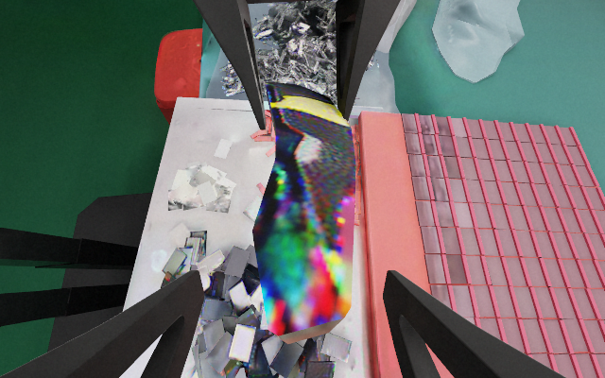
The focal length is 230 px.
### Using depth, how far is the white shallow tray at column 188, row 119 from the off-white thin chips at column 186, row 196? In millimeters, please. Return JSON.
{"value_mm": 118}

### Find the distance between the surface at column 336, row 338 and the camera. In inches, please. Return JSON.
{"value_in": 9.6}

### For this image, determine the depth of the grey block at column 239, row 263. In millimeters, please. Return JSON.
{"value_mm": 259}

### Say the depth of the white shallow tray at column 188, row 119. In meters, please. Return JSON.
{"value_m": 0.339}

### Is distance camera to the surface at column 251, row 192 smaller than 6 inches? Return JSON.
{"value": false}

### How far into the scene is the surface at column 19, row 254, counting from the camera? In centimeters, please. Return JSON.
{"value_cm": 37.4}

